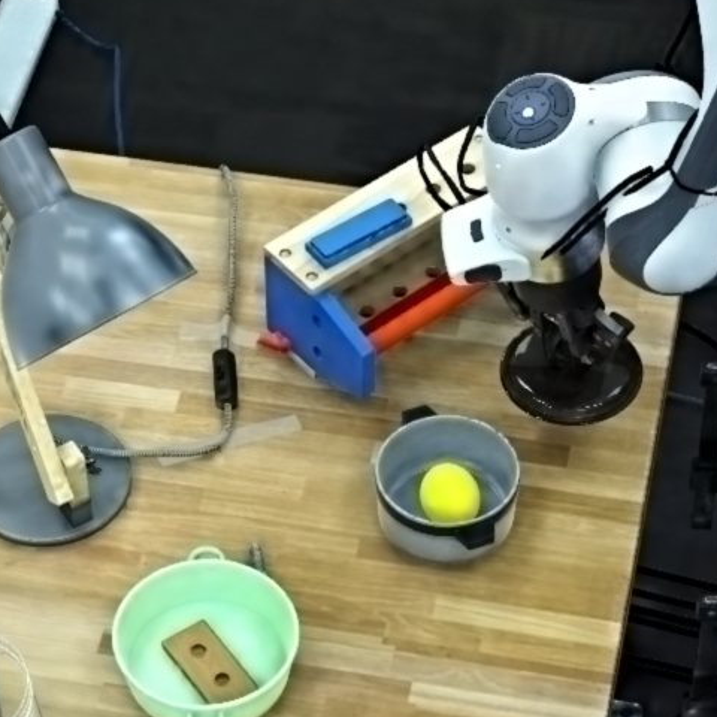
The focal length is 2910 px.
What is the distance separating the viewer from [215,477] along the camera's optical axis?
258.4 centimetres

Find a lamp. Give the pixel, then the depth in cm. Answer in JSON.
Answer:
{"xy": [48, 274], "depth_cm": 211.7}

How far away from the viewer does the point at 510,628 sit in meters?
2.472

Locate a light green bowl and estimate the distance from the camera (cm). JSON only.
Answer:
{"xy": [238, 595], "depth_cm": 246.6}

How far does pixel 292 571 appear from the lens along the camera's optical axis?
2.513 m

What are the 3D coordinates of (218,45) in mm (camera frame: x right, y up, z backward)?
(-197, 440, -4109)

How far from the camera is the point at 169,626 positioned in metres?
2.468

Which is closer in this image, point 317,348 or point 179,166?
point 317,348

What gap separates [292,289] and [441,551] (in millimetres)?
283

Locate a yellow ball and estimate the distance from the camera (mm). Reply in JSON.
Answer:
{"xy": [454, 504], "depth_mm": 2504}

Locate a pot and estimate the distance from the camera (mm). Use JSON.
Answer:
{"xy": [487, 466], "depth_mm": 2571}

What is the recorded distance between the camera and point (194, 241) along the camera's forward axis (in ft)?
9.129

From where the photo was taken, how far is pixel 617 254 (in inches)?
88.36

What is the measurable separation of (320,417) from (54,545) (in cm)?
27.5

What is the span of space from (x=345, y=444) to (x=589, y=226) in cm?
41.6

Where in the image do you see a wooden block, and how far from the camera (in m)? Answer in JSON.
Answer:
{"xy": [184, 646], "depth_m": 2.443}

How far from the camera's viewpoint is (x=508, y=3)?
416.4cm

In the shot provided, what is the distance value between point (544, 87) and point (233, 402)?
20.16 inches

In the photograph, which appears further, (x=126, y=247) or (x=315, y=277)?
(x=315, y=277)

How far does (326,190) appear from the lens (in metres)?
2.828

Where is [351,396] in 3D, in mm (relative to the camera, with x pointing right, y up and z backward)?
(-6, -35, -2648)
